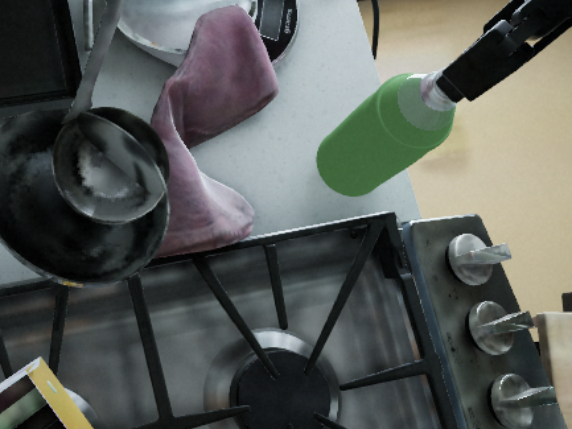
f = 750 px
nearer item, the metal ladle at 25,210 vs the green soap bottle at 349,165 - The metal ladle.
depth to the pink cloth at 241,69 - 74.0 centimetres.
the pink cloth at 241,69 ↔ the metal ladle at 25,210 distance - 45.5 centimetres.
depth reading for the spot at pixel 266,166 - 77.1 centimetres.
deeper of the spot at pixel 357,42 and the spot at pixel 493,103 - The spot at pixel 493,103.
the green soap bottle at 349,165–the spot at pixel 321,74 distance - 14.2 centimetres.
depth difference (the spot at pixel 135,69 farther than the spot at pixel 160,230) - 45.6 centimetres.
